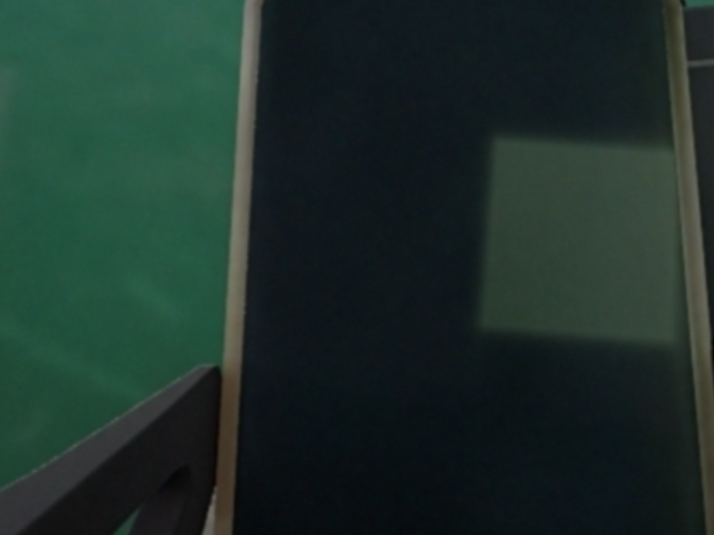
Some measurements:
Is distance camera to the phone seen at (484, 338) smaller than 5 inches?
yes
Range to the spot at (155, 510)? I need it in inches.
4.3 inches from the camera.
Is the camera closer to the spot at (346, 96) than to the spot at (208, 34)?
yes
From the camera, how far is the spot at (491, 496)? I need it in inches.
Looks like 4.2 inches.
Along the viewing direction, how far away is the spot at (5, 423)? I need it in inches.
I'd say 9.1 inches.
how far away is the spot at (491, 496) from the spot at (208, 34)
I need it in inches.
My estimate is 6.9 inches.
